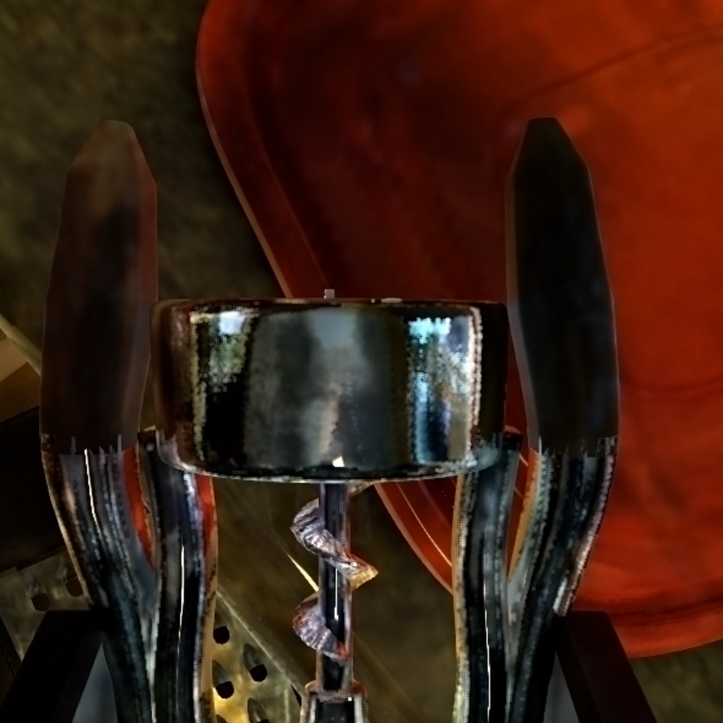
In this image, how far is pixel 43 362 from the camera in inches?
3.75

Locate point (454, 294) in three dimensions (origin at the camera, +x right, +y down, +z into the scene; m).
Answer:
(0.017, -0.012, 0.189)

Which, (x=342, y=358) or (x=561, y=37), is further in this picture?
(x=561, y=37)

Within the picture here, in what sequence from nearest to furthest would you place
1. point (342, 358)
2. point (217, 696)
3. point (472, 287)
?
point (342, 358)
point (472, 287)
point (217, 696)

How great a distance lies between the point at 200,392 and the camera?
8.7 cm

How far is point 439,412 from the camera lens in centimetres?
8.6

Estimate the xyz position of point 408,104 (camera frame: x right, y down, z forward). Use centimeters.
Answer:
(0.9, -4.8, 19.1)

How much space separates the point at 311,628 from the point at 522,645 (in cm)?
2.1

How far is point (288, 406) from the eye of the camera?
8.3 cm

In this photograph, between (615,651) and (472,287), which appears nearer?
(615,651)

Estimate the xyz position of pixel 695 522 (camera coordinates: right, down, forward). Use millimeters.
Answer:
(65, 31, 196)

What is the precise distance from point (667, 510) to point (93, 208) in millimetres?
137

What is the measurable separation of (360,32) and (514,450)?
118 millimetres

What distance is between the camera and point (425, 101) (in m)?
0.192

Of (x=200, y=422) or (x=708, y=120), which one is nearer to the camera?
(x=200, y=422)

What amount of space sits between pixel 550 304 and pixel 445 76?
111mm

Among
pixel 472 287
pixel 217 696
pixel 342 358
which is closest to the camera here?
pixel 342 358

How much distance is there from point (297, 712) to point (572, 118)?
0.677 feet

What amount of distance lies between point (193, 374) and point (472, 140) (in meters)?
0.120

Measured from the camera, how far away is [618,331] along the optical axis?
0.196 meters

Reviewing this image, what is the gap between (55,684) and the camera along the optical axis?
9.1 cm

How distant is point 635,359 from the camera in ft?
0.644

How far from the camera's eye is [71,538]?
9.6 cm
